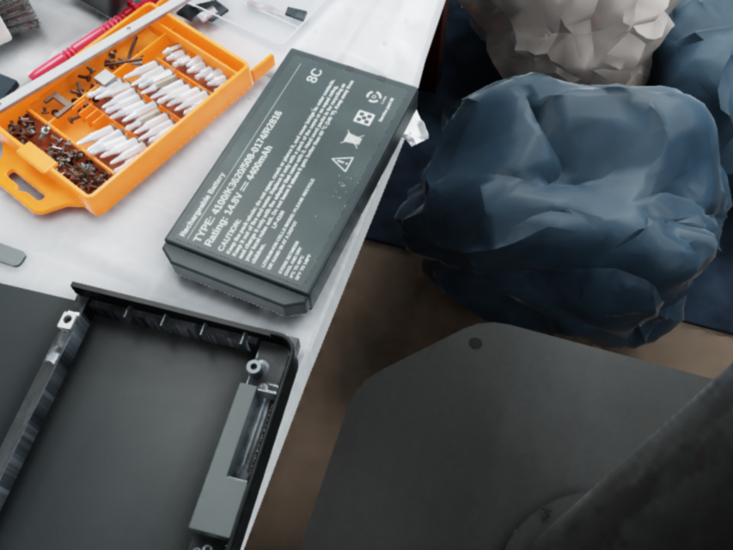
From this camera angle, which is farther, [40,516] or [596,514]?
[596,514]

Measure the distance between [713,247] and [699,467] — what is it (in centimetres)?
72.0

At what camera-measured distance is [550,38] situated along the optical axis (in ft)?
3.837

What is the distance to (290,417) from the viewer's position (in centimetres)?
34.1

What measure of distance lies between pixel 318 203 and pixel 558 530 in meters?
0.285

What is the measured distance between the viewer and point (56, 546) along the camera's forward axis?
29.7 cm

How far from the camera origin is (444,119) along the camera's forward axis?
1.085 metres

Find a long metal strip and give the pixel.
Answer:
[61,68]

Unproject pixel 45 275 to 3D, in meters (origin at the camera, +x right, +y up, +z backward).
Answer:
(-0.159, 0.000, -0.364)

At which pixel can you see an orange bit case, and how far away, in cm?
(125, 100), 40.5 cm

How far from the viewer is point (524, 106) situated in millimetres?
967

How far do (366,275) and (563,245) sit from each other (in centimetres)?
38.9

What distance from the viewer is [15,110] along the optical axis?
1.316 ft

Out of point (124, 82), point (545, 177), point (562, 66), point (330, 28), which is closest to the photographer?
point (124, 82)

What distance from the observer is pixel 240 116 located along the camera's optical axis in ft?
1.350

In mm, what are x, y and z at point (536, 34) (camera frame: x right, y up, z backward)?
(274, 387, -1173)

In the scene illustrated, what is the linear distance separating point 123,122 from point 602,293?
68.6 centimetres

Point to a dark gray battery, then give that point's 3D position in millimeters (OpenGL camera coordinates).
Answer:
(311,106), at (-29, 90, -391)

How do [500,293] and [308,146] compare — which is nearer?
[308,146]

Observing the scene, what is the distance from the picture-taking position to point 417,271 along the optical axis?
3.964 feet
